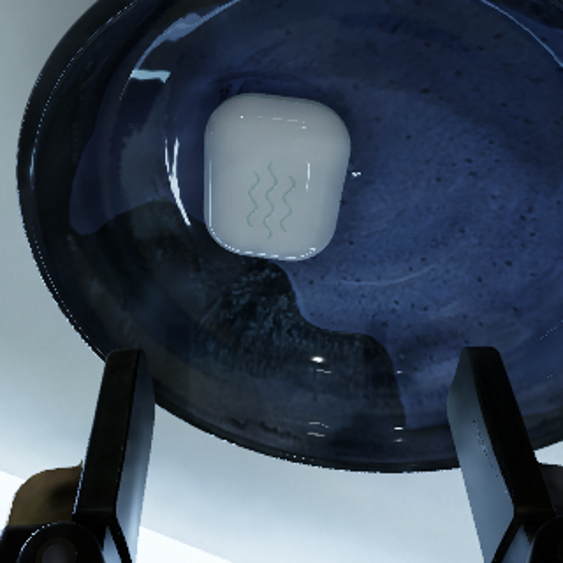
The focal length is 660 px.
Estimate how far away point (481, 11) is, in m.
0.17
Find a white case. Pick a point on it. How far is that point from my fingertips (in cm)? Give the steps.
Where the fingertips would meet: pixel (300, 351), depth ≈ 14.5 cm
White case: pixel (277, 160), depth ≈ 19.8 cm
Ahead = object depth − fingertip depth = 19.8 − 14.5 = 5.3 cm
Right of the fingertips ≈ -0.4 cm
Down from the fingertips ≈ -5.2 cm
Straight-line distance = √(ahead² + right² + down²) = √(5.3² + (-0.4)² + (-5.2)²) = 7.4 cm
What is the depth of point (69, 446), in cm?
41.1
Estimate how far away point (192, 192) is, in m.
0.23
